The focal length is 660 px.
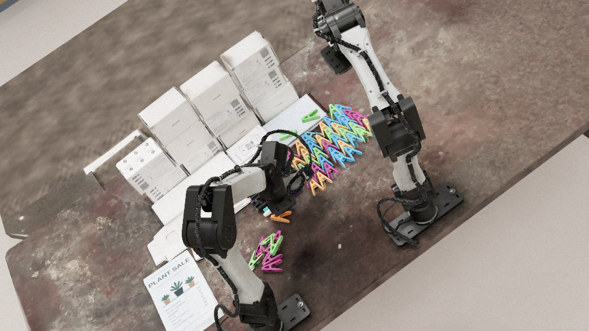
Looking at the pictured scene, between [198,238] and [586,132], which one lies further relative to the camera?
[586,132]

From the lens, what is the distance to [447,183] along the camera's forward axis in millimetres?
1627

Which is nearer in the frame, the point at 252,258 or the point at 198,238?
the point at 198,238

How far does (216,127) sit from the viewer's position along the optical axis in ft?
6.145

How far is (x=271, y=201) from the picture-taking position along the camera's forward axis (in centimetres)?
163.2

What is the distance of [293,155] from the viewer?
1610 mm

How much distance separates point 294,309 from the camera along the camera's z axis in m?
1.566

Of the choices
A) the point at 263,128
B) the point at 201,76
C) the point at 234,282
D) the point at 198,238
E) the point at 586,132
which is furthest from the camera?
the point at 586,132

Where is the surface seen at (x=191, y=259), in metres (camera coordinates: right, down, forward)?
(-0.278, 0.253, 1.773)

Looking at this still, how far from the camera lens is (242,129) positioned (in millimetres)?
1933

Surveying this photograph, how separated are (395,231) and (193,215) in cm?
51.7

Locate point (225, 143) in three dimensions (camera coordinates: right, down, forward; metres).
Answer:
(-0.202, -0.065, 1.932)

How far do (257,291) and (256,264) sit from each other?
25.4 centimetres

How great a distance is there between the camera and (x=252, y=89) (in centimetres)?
186.6

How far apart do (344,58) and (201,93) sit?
1.595 feet

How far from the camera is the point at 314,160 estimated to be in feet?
5.966

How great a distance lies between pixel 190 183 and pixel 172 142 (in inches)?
5.92

